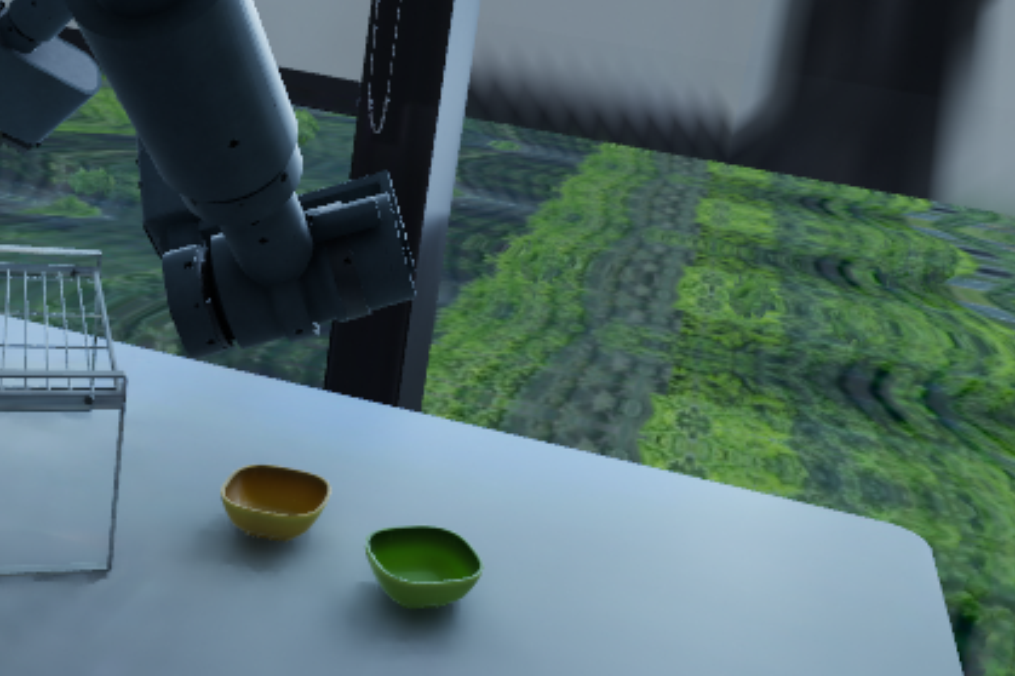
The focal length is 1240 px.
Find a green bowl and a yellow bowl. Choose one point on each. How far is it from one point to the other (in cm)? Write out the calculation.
Green bowl: at (439, 565), depth: about 107.7 cm
Yellow bowl: at (279, 502), depth: about 114.9 cm
Offset across the image: about 15.4 cm
Depth offset = 114.9 - 107.7 = 7.2 cm
Distance = sqrt(offset across the image^2 + depth offset^2) = sqrt(15.4^2 + 7.2^2) = 17.0 cm
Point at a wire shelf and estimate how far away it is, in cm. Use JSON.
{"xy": [100, 400], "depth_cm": 96.9}
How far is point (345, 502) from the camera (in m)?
1.19
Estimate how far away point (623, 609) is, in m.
1.07
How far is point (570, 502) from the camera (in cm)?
125.6
